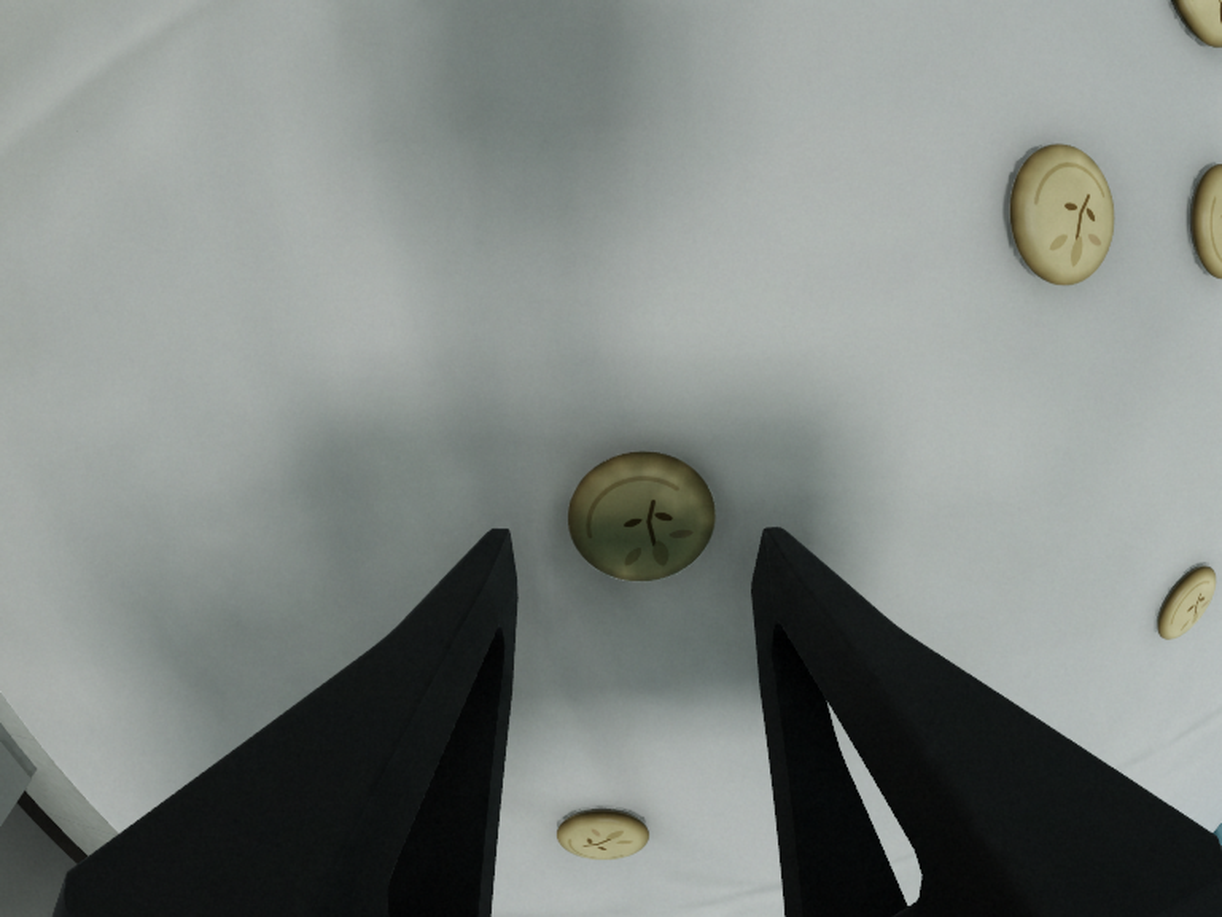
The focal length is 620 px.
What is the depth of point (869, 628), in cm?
6.0
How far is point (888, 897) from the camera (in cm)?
6.3
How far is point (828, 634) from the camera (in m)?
0.063
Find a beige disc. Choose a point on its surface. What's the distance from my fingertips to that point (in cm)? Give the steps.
Where the fingertips would meet: at (636, 557), depth ≈ 9.6 cm
Beige disc: at (645, 522), depth ≈ 10.1 cm
Ahead = object depth − fingertip depth = 10.1 − 9.6 = 0.5 cm
Right of the fingertips ≈ 0.2 cm
Down from the fingertips ≈ -0.5 cm
Distance = √(ahead² + right² + down²) = √(0.5² + 0.2² + (-0.5)²) = 0.7 cm
